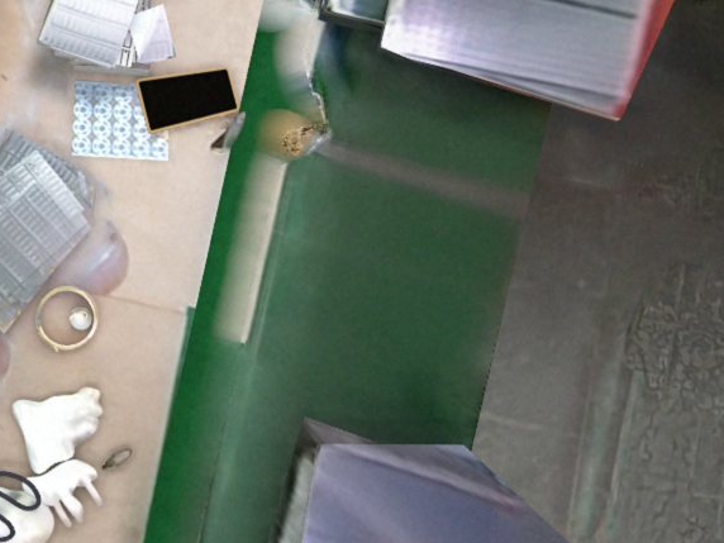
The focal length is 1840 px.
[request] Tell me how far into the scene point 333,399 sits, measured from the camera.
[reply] Approximately 3.05 metres.
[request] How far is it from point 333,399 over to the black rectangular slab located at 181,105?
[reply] Roughly 0.54 metres.
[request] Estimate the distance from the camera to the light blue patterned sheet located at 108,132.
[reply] The camera is 2.97 metres from the light blue patterned sheet located at 108,132.
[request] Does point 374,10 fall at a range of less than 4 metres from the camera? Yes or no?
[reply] yes
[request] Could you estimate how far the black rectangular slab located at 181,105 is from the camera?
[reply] The camera is 2.99 metres from the black rectangular slab located at 181,105.
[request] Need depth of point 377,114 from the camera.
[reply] 3.13 metres or so.
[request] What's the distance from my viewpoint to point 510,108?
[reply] 3.18 metres.
